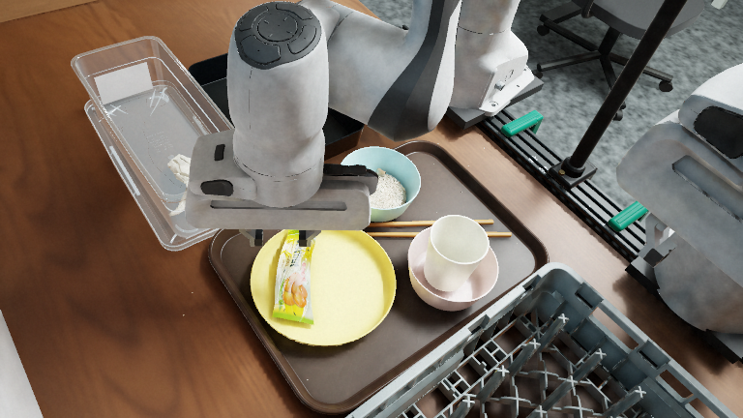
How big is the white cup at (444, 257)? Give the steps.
Real size ≈ 10.1 cm
Opposite edges: (427, 281), (474, 220)
Size in the image = √((474 - 427)² + (281 - 220)²) = 77 px
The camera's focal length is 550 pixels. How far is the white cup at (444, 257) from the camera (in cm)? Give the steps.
Distance from the camera = focal length × real size / size in the image = 550 × 10.1 / 77 = 72.1 cm
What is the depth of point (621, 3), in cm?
206.6
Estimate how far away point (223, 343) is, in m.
0.664
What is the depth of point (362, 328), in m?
0.690
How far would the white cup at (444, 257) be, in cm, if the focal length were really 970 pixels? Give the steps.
Distance from the camera = focal length × real size / size in the image = 970 × 10.1 / 77 = 127.2 cm
